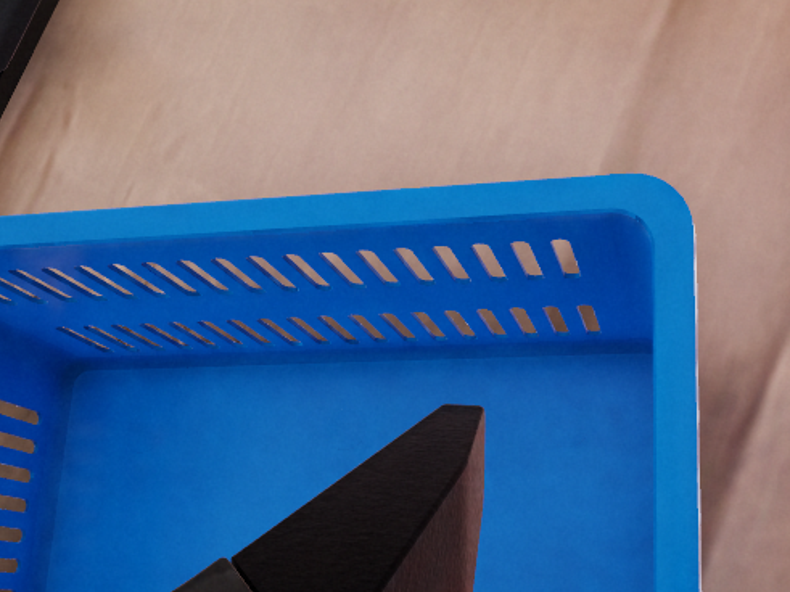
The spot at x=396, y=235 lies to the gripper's left.
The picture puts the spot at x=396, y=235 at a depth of 7.9 in.
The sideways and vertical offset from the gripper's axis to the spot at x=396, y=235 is 1.6 in left and 0.5 in down.
